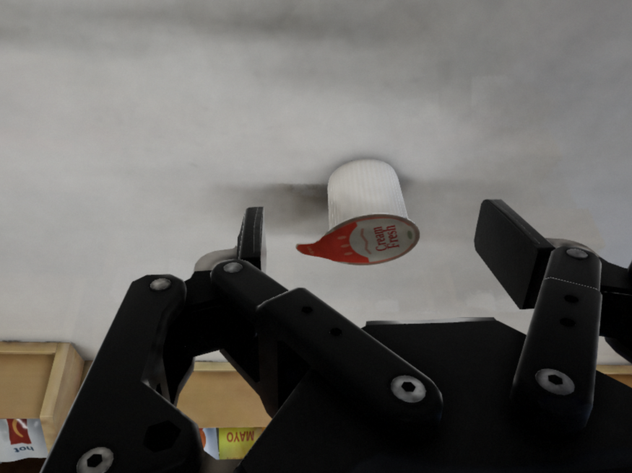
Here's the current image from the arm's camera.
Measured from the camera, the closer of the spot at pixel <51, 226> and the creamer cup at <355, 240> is the creamer cup at <355, 240>.
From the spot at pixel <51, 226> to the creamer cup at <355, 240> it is 5 inches.
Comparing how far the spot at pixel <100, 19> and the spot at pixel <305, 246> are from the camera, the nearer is the spot at pixel <100, 19>.
